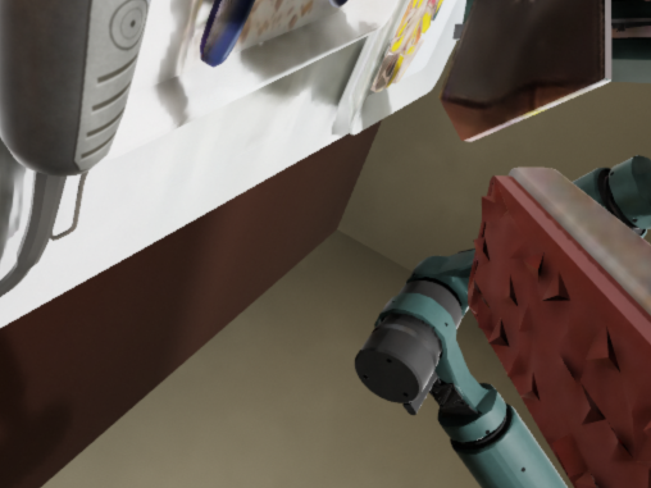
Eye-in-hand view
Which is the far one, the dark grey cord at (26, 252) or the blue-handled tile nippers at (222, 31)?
the blue-handled tile nippers
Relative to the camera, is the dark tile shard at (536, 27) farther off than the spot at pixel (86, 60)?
yes
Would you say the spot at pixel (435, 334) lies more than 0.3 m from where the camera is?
yes
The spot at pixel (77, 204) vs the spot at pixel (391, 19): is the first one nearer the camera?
yes
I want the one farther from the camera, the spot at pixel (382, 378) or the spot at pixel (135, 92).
the spot at pixel (382, 378)
